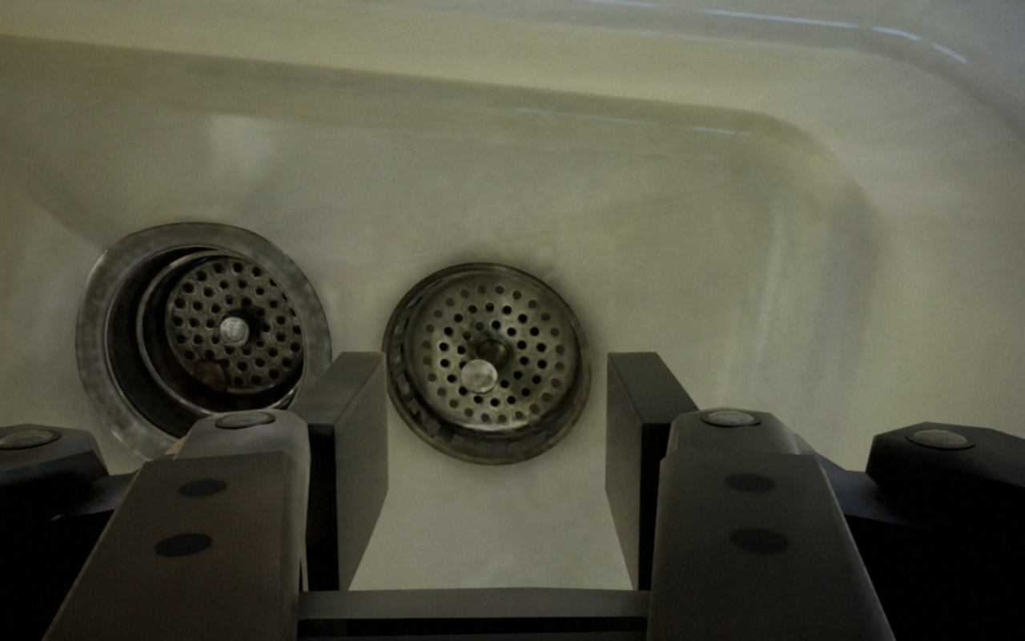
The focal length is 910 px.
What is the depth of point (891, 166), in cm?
27.9
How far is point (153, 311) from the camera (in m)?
0.432
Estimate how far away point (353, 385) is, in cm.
11.4
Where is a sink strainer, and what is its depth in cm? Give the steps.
Position in the image: (487, 373)
Endpoints: (473, 262), (502, 465)
Size in pixels = sqrt((502 - 473)**2 + (465 - 262)**2) = 205 px
Actual size ~ 8.3 cm
Depth = focal length * actual size / size in pixels = 910 * 8.3 / 205 = 36.8 cm
